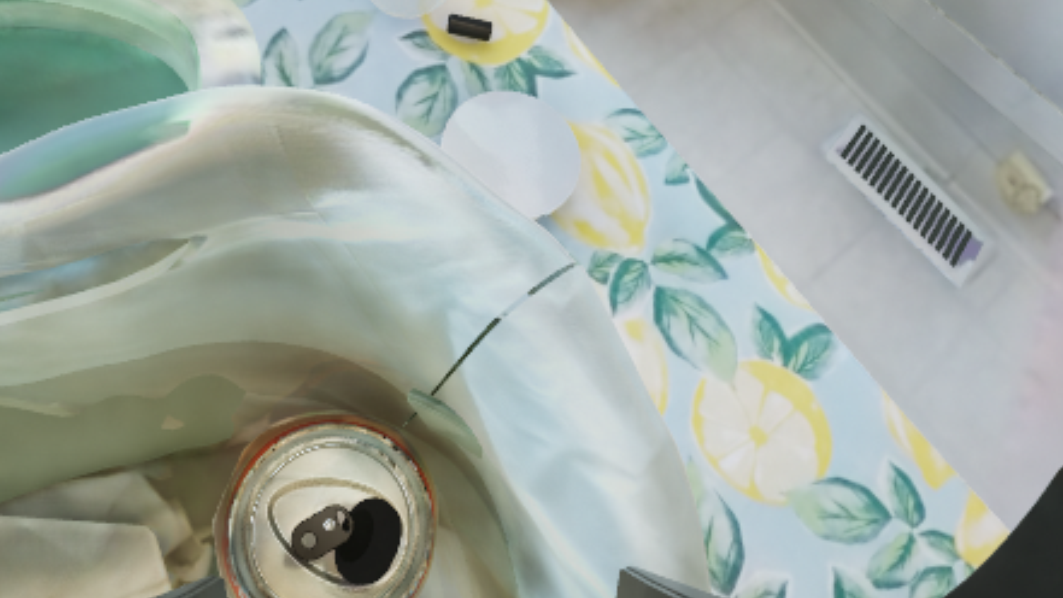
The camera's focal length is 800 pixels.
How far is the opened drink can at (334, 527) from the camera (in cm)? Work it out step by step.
Actual size ≈ 6.2 cm
Endpoints: (219, 506), (435, 546)
Size in pixels = √((435 - 219)² + (546 - 506)²) = 220 px
Distance from the camera = focal length · actual size / size in pixels = 800 · 6.2 / 220 = 22.5 cm
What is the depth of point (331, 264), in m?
0.192
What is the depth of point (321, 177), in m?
0.168
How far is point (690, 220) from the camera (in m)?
0.455
